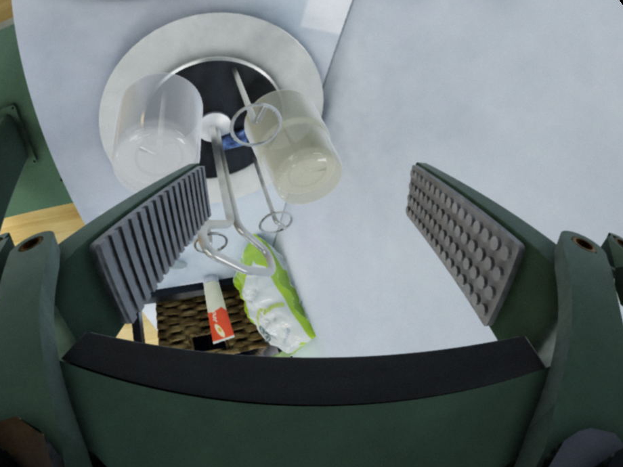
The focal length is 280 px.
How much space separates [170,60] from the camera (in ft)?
0.715

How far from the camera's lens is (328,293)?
404 mm

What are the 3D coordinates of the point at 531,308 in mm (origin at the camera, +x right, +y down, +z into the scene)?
(43, 14, 40)

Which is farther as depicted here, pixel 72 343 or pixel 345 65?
pixel 345 65

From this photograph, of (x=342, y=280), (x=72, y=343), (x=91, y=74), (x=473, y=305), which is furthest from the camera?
(x=342, y=280)

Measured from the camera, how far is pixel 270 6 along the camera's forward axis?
22.0 cm

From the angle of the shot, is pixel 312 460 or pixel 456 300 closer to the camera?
pixel 312 460

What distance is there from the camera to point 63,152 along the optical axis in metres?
0.245

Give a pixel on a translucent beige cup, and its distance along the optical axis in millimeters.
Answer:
[293,153], 226 millimeters

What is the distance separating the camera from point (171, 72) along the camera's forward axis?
22.4 centimetres

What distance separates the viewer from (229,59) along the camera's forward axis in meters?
0.238

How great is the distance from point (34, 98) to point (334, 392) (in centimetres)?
38.5

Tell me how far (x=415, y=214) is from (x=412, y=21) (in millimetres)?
199

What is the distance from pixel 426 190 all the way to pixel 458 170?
4.60 inches

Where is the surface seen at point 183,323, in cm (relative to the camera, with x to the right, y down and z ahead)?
(-32.6, 22.9, 63.0)

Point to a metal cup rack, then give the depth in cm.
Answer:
[228, 110], 29.0 cm

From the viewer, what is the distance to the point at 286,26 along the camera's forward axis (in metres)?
0.246

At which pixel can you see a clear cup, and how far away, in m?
(143, 124), 0.146 m

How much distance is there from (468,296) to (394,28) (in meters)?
0.252

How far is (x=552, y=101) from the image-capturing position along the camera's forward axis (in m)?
0.104
